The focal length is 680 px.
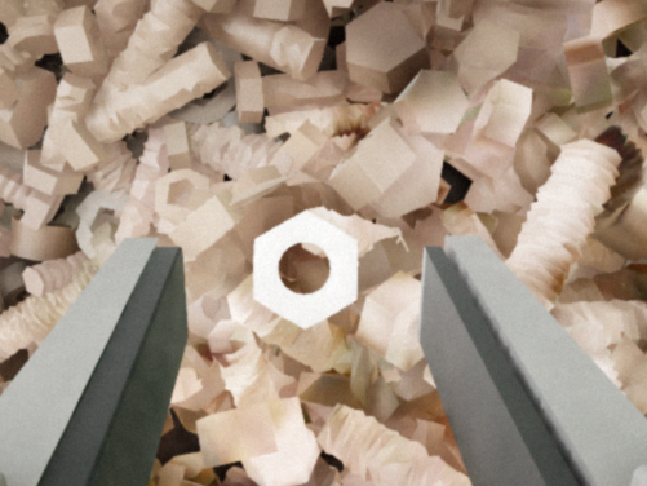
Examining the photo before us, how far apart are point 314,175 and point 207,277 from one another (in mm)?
30

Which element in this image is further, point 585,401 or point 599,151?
point 599,151

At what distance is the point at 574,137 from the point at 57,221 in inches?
3.66

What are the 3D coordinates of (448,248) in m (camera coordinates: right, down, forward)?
(0.015, 0.001, 0.080)

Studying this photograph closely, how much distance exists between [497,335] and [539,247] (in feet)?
0.147

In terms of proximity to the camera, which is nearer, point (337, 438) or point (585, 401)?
point (585, 401)

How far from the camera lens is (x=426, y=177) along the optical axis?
4.12 inches

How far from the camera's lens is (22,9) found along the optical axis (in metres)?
0.105

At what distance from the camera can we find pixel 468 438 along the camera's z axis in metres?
0.061

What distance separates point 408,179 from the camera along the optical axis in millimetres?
104

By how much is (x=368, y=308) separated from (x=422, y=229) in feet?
0.076

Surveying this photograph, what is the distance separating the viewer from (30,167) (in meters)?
0.114

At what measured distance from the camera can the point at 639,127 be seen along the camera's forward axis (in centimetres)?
13.0

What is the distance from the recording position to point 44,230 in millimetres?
120

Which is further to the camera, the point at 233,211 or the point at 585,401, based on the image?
the point at 233,211

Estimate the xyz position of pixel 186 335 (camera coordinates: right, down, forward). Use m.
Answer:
(-0.017, 0.011, 0.082)

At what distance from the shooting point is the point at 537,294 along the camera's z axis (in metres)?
0.100
